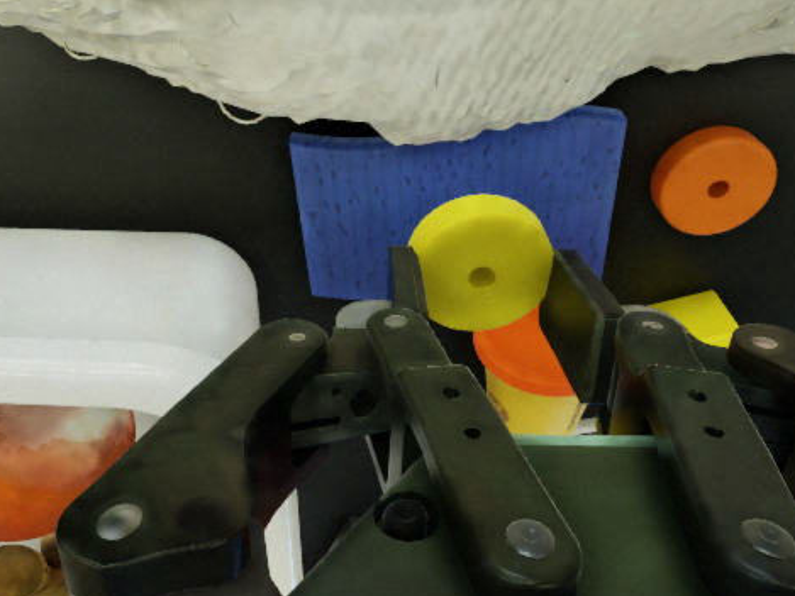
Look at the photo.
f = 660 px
From the end effector fingertips to the orange disc at (706, 188) it is 0.100 m.
